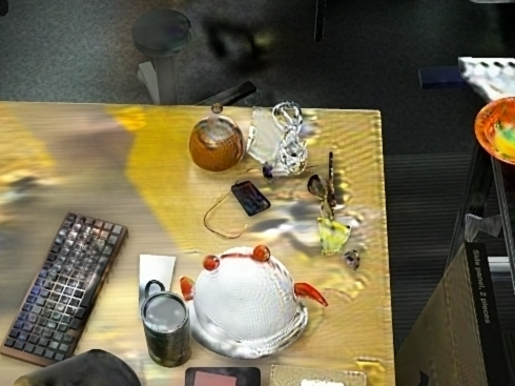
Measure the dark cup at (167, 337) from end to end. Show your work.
Real size ≈ 15.1 cm
Edges: (162, 284), (170, 368)
Size in the image = √((170 - 162)² + (368 - 284)²) = 84 px
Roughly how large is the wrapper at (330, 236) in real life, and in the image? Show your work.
Real size ≈ 5.3 cm
Edges: (319, 236), (347, 236)
Size in the image = 347 - 319 = 28 px
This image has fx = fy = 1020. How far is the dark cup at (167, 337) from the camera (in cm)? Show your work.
Depth = focal length · real size / size in the image = 1020 · 15.1 / 84 = 183.4 cm
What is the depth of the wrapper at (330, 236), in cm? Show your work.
Depth = focal length · real size / size in the image = 1020 · 5.3 / 28 = 193.1 cm
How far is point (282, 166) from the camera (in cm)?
200.6
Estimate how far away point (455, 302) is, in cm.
202.3
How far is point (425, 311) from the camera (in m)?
2.196
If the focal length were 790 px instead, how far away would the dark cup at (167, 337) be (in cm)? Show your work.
Depth = focal length · real size / size in the image = 790 · 15.1 / 84 = 142.0 cm
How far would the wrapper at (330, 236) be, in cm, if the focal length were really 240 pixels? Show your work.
Depth = focal length · real size / size in the image = 240 · 5.3 / 28 = 45.4 cm
